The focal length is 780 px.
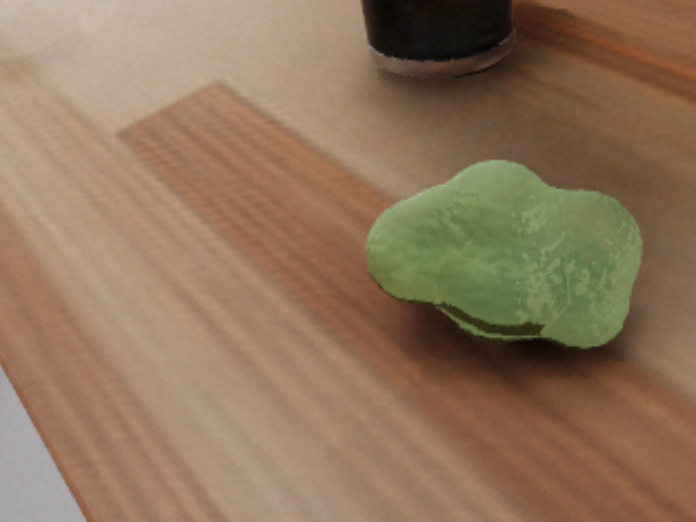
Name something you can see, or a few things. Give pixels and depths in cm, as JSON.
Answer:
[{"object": "green broccoli", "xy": [516, 287], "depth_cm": 10.7}]

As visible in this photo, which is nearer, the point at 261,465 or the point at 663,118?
the point at 261,465

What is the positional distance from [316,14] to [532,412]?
14.3 centimetres

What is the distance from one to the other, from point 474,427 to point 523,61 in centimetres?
10.1

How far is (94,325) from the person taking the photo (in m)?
0.145

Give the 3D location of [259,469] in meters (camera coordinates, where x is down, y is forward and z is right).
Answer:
(0.031, 0.117, -0.013)

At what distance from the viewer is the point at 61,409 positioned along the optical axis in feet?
0.432

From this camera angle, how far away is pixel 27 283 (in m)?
0.157

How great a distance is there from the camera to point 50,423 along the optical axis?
0.427 feet

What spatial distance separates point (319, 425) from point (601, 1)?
0.451ft

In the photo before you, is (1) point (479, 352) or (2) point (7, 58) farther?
(2) point (7, 58)

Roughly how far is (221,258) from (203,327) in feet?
0.057

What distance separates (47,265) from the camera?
16.0 cm

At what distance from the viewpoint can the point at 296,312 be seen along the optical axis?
0.138m

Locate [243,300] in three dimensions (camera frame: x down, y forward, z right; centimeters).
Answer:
(0.7, 14.2, -1.9)

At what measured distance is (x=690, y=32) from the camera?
17.9cm

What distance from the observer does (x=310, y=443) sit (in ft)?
0.388

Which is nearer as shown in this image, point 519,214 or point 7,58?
point 519,214
